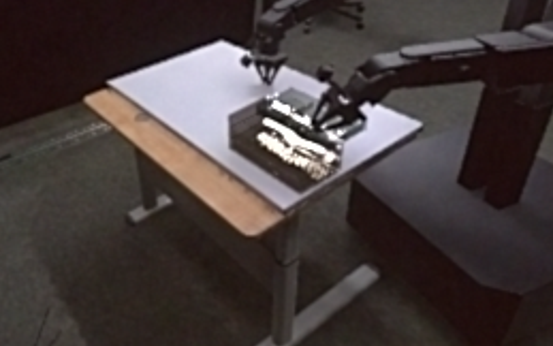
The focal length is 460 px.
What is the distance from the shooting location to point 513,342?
1564mm

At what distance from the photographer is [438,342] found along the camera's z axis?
1.533 meters

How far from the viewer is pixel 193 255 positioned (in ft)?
5.514

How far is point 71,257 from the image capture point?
1612mm

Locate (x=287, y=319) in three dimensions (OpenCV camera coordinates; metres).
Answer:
(-0.005, 0.381, 1.351)

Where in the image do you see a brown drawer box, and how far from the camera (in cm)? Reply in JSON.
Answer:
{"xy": [289, 146], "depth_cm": 103.0}

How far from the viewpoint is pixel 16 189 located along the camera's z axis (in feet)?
6.121

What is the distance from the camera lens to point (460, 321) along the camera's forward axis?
1.507 meters

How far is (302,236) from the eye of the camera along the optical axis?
1.803 meters

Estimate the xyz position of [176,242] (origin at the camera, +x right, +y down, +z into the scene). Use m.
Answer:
(-0.398, 0.254, 1.719)

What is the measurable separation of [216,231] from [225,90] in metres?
0.429

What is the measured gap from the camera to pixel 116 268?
5.245 ft
